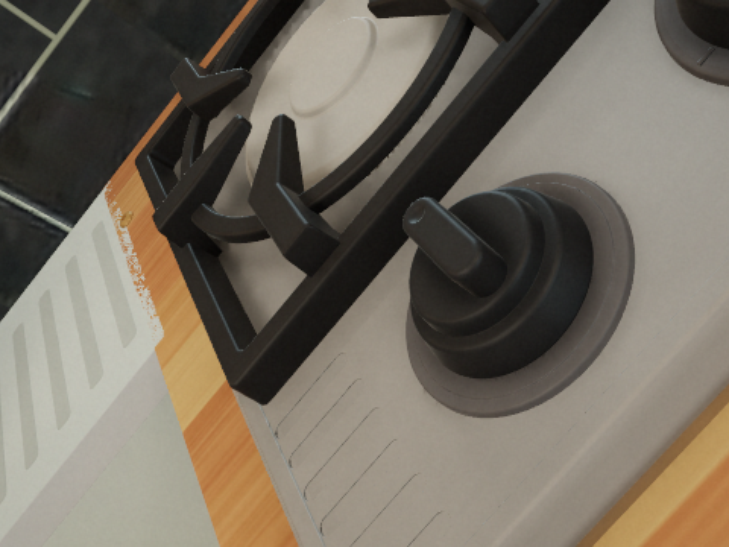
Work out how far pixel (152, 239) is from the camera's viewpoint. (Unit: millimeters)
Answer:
~302 millimeters
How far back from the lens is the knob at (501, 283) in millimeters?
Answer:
~136 millimeters
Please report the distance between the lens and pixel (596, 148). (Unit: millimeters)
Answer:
~156 millimeters
